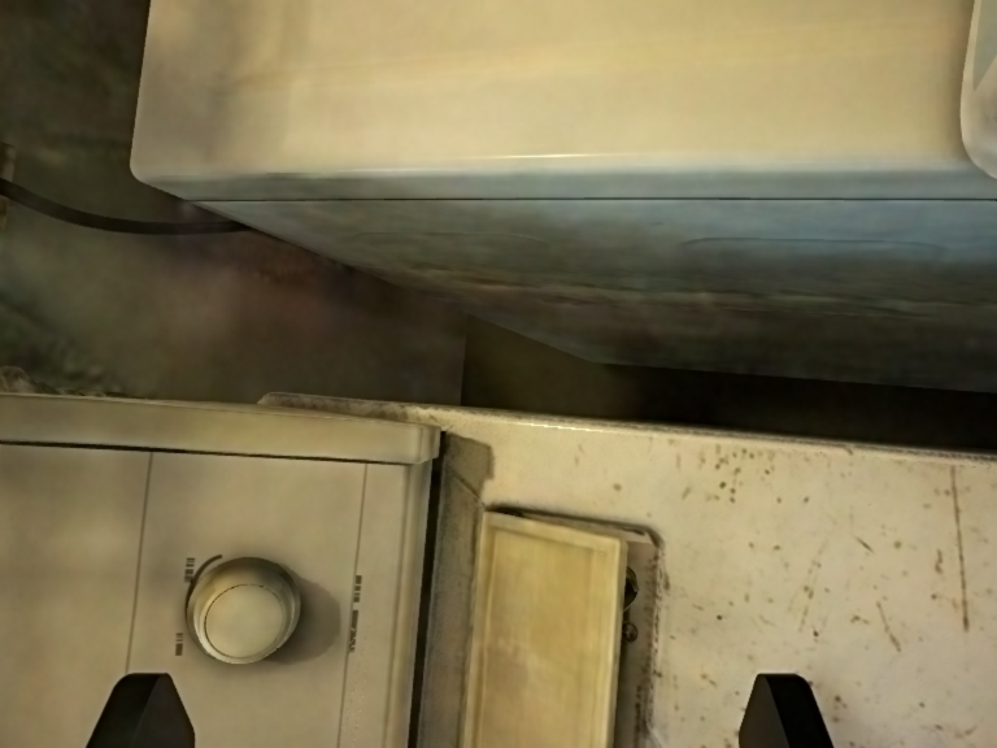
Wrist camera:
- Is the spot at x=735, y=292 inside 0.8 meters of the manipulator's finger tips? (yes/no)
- yes
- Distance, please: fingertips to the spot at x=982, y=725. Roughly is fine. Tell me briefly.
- 0.28 meters in a straight line.
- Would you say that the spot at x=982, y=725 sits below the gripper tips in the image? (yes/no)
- Yes.
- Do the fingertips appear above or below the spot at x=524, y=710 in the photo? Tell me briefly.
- In the photo, the fingertips are above the spot at x=524, y=710.
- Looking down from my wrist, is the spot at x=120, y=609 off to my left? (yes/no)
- yes
